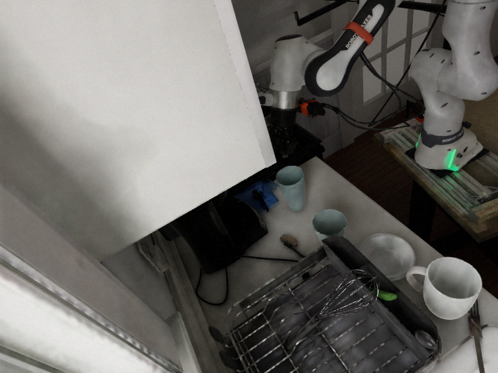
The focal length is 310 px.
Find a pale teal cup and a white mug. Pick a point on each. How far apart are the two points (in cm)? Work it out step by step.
Pale teal cup: pixel (294, 175), depth ~ 101.0 cm
White mug: pixel (449, 276), depth ~ 70.1 cm
Difference in the image plane ~ 38.6 cm
Depth difference = 101.0 - 70.1 = 30.9 cm
Straight-line distance = sqrt(difference in the image plane**2 + depth difference**2) = sqrt(38.6**2 + 30.9**2) = 49.4 cm
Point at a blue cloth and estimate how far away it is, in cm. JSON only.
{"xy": [243, 195], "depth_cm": 113.4}
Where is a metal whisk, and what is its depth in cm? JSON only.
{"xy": [313, 321], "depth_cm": 68.7}
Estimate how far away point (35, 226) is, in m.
0.329
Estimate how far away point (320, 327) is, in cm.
76.2
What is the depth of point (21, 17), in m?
0.280
